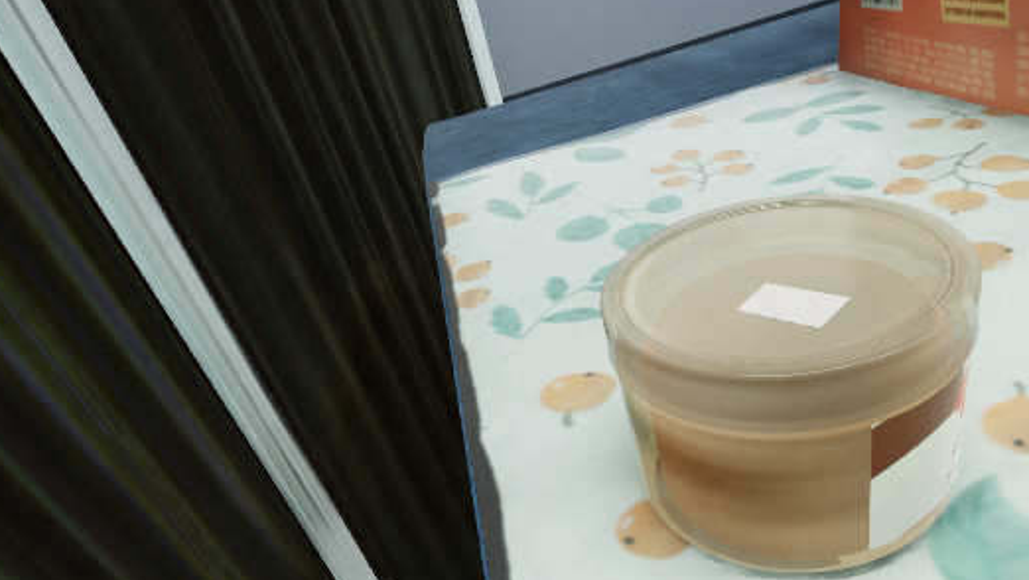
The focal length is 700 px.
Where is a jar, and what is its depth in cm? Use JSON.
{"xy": [882, 470], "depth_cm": 14.7}
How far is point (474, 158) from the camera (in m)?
0.532
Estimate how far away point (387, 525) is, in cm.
84.3
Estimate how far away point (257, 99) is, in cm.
63.6
